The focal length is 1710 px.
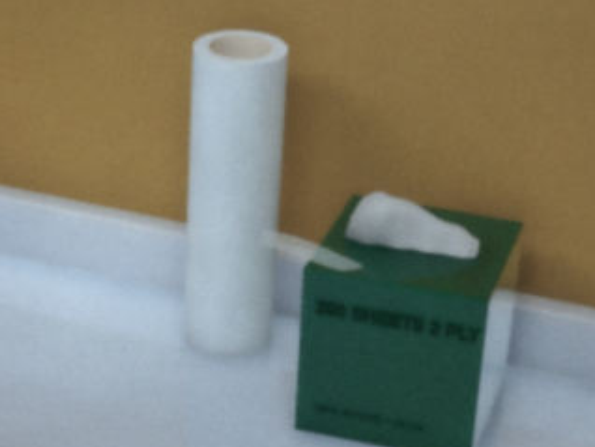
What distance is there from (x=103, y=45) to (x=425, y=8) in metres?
0.24

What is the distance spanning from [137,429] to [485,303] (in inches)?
9.41

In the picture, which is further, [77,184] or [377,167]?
[77,184]

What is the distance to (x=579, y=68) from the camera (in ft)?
3.55

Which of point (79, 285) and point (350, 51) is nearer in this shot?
point (350, 51)

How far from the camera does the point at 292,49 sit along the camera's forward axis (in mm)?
1149

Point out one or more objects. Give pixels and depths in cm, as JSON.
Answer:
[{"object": "green tissue box", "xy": [449, 326], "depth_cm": 102.2}, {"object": "white paper roll", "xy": [234, 139], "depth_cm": 109.0}]

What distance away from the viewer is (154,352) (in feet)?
3.83

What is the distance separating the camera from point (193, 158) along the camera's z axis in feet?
3.65

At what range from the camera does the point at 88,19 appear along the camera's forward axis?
1.20m

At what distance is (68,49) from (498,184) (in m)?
0.32

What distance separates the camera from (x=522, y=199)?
1.13 meters

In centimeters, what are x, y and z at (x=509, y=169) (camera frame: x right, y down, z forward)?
(13.9, -3.5, 112.8)

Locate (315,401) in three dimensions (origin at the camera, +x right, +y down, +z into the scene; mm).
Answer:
(11, 112, 1074)

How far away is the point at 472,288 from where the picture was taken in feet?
3.35

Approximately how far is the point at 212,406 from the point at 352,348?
0.377 ft

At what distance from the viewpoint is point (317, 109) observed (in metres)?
1.16
